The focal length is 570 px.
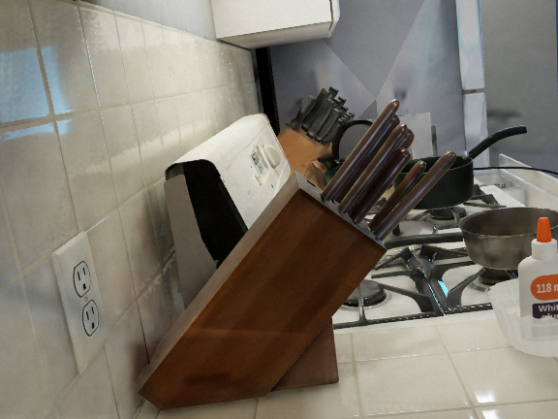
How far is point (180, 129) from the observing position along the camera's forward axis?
0.98 meters

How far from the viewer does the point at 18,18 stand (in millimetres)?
485

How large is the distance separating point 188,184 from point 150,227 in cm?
8.4

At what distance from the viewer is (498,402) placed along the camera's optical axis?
56.9 centimetres

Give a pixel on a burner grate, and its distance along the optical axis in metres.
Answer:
(445, 299), 0.837 metres

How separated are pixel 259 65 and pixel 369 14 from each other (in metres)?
0.45

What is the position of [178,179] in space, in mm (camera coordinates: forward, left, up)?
(735, 127, 38)

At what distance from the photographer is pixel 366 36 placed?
82.74 inches

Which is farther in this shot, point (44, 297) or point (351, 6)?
point (351, 6)

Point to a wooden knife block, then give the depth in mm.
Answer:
(269, 316), 614 mm

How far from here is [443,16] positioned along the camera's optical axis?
6.783ft

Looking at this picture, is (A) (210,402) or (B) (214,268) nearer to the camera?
(A) (210,402)

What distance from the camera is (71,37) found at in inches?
22.97

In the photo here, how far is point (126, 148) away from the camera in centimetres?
70.6

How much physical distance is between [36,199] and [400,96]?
6.024ft

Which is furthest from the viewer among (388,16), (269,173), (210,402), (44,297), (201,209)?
(388,16)

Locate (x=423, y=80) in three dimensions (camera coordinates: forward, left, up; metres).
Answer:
(2.125, -0.539, 0.478)

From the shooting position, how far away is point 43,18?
1.734 ft

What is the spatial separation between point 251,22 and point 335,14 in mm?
208
